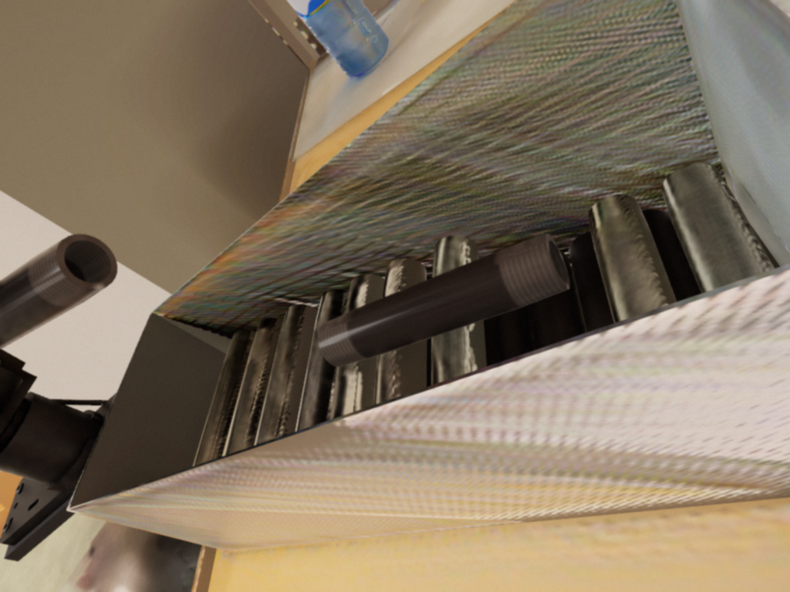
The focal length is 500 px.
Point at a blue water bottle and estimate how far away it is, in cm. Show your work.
Position in the image: (361, 30)
Edges: (319, 42), (365, 6)
Apparent size = sqrt((365 - 319)**2 + (42 - 6)**2) = 58 px
Actual size ~ 5.8 cm
Depth = focal length * actual size / apparent size = 500 * 5.8 / 58 = 50.0 cm
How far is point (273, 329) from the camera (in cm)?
27.1
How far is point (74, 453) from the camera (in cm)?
41.4
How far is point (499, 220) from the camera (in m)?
0.22
